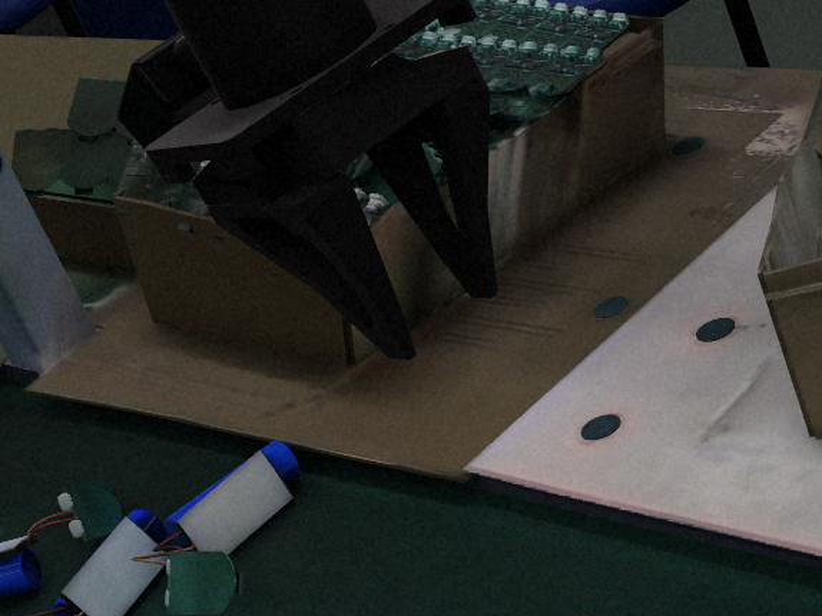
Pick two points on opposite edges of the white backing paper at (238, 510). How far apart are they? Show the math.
True span ≈ 2.7 cm
Endpoints: (217, 485), (254, 529)
Apparent span = √((254 − 217)² + (529 − 485)²) = 57 px
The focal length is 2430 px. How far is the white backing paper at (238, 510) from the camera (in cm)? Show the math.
Depth = focal length × true span ÷ apparent span = 2430 × 2.7 ÷ 57 = 115.1 cm
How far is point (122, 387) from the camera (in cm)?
124.8
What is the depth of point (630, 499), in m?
0.98
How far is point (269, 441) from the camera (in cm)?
114.4
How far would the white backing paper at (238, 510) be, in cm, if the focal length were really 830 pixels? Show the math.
Depth = focal length × true span ÷ apparent span = 830 × 2.7 ÷ 57 = 39.3 cm
